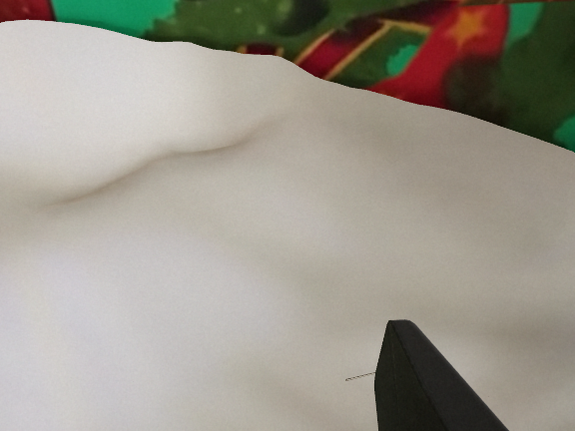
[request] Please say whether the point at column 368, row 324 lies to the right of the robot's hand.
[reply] yes
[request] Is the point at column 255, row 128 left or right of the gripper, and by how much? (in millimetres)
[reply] right: 27mm
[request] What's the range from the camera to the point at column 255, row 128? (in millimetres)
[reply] 241mm
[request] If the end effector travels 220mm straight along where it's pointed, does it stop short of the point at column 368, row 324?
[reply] no
